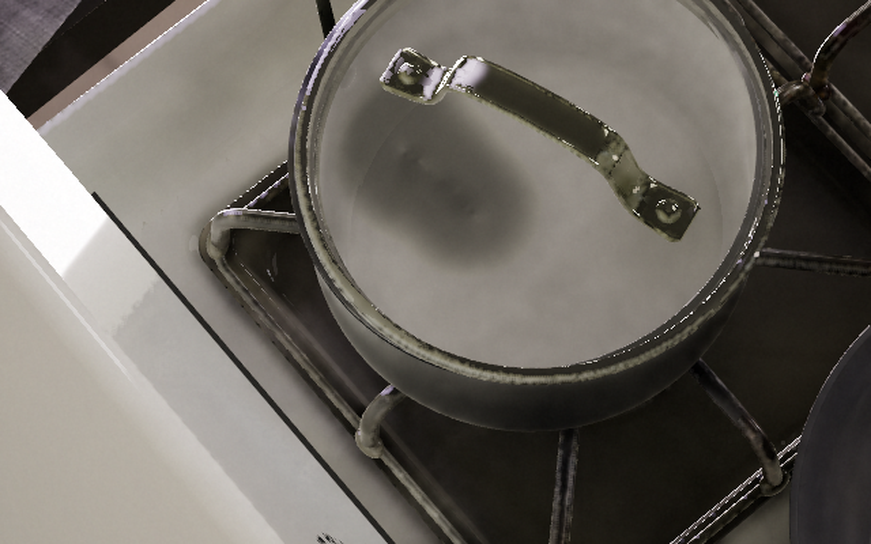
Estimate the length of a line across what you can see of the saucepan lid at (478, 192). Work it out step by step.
Real size ≈ 16.5 cm
Opposite edges: (298, 192), (780, 192)
Size in the image = 780 - 298 = 482 px
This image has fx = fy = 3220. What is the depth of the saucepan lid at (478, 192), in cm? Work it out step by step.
Distance from the camera = focal length * real size / size in the image = 3220 * 16.5 / 482 = 110.2 cm
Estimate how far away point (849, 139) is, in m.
1.242
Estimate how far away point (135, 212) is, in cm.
125.1
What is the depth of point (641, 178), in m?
1.091
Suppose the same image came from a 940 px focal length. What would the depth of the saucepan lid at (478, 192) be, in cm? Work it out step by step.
Distance from the camera = focal length * real size / size in the image = 940 * 16.5 / 482 = 32.2 cm
